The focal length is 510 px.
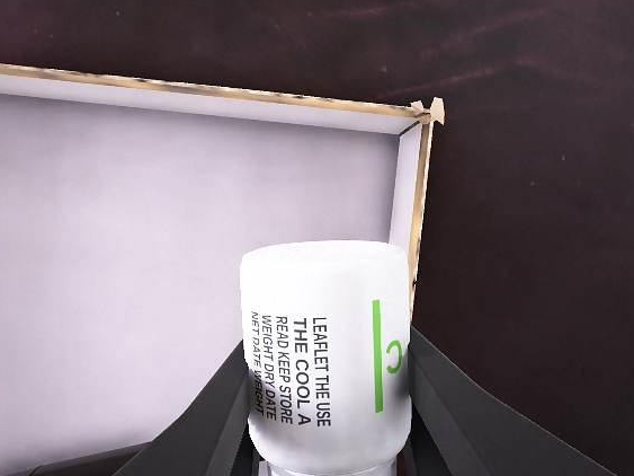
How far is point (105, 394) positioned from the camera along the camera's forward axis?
0.670 ft

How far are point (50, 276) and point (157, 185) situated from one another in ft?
0.18

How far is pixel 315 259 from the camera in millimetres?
86

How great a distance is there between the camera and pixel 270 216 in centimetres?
19.9

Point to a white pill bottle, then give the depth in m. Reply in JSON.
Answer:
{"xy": [338, 290], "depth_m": 0.085}

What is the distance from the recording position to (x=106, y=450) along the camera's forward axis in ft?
0.68

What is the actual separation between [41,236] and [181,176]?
59 mm

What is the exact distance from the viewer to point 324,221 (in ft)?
0.65

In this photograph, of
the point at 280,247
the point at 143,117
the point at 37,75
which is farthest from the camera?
the point at 143,117

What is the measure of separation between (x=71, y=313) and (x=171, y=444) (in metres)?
0.15

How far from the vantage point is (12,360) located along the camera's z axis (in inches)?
7.97

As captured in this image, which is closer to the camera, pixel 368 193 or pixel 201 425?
pixel 201 425

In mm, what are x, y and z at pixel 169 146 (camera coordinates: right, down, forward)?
(-56, -35, 196)

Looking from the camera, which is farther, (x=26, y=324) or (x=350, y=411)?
(x=26, y=324)

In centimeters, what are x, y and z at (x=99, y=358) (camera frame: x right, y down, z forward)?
(-8.6, 4.8, 20.3)

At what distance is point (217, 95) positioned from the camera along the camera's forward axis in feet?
0.55

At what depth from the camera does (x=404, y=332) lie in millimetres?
94

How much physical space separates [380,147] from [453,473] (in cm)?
14.4
